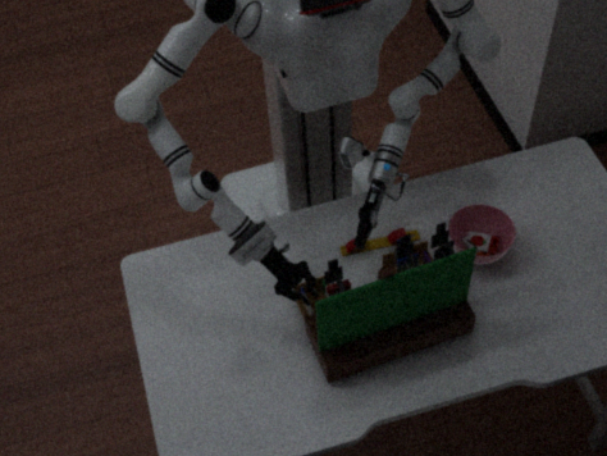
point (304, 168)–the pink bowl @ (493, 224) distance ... 2 ft
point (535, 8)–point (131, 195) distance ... 5 ft
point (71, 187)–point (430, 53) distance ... 5 ft
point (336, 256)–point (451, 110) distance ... 5 ft
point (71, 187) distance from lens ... 10 ft
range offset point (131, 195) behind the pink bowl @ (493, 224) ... 4 ft
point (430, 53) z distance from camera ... 11 ft
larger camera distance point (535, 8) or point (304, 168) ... point (535, 8)
